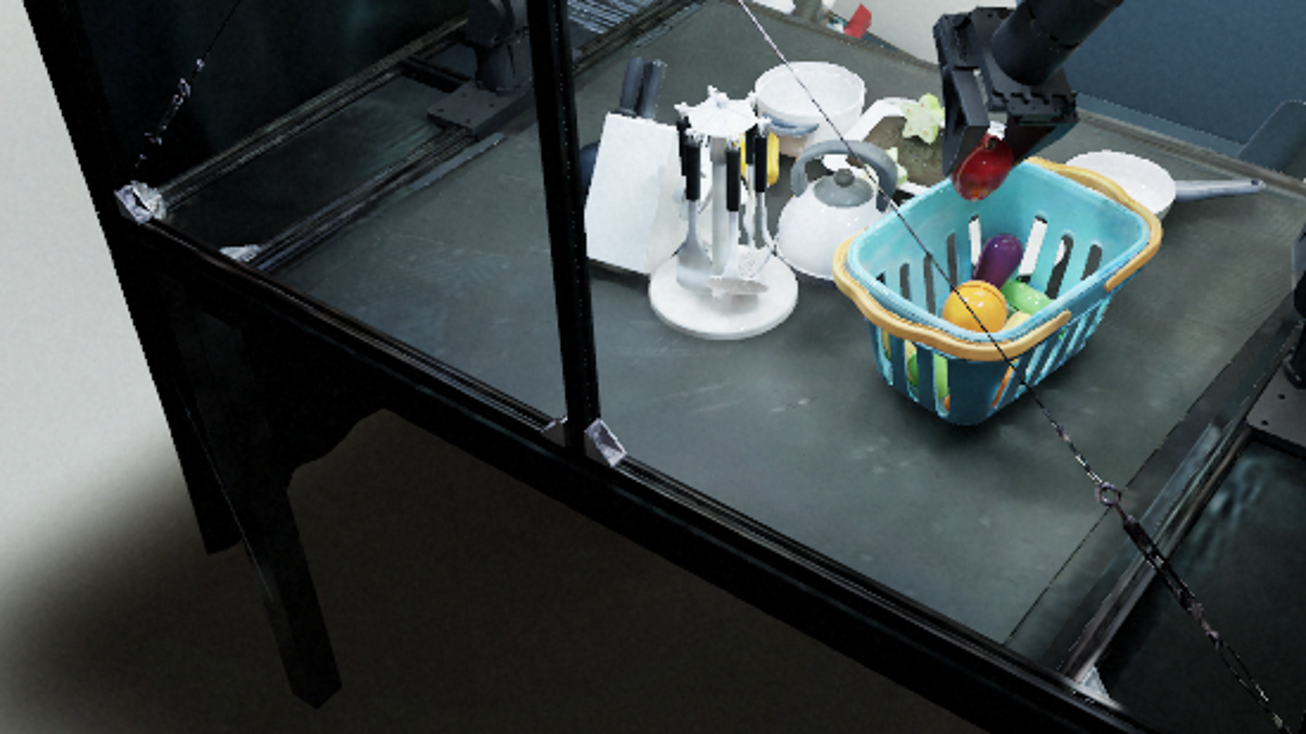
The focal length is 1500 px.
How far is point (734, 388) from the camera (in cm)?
132.6
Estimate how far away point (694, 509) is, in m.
1.192
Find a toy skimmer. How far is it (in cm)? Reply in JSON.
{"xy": [734, 281], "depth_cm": 134.2}
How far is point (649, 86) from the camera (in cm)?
139.9
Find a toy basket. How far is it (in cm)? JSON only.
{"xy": [1126, 219], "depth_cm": 128.7}
